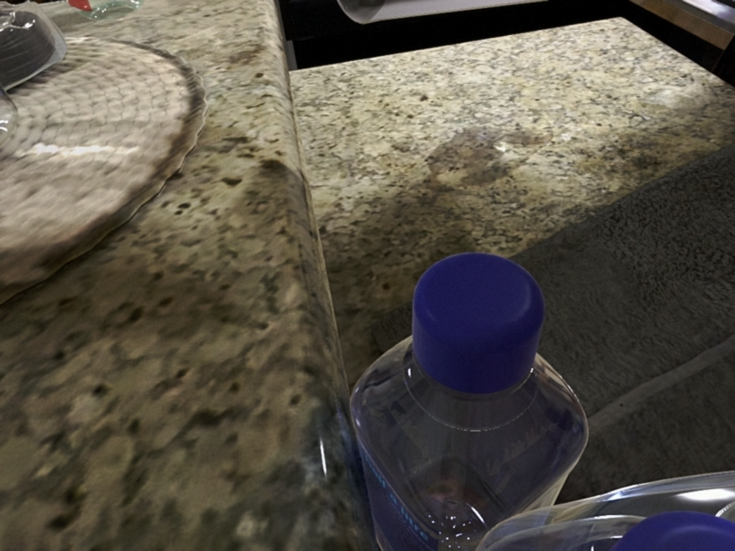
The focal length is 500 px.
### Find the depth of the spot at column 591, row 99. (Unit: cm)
53.0 cm

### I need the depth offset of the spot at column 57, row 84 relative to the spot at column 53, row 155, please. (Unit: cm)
7.3 cm

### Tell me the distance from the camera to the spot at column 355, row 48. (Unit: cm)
172.4 cm

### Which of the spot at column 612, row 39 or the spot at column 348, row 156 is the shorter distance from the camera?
The spot at column 348, row 156

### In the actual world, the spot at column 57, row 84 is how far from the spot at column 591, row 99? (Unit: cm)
49.2 cm

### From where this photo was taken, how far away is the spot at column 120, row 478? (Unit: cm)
15.9 cm

